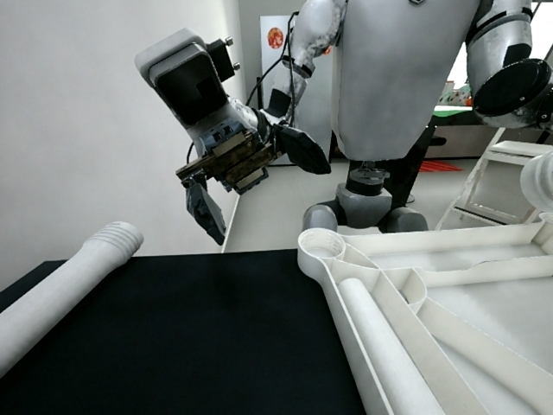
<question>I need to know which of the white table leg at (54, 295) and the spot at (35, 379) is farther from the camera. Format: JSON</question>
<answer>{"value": "white table leg at (54, 295)"}</answer>
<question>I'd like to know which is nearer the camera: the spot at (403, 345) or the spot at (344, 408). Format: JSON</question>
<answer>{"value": "spot at (344, 408)"}</answer>
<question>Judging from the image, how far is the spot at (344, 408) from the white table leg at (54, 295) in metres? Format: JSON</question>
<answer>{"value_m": 0.276}</answer>
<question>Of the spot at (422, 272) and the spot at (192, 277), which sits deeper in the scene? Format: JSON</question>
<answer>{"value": "spot at (192, 277)"}</answer>
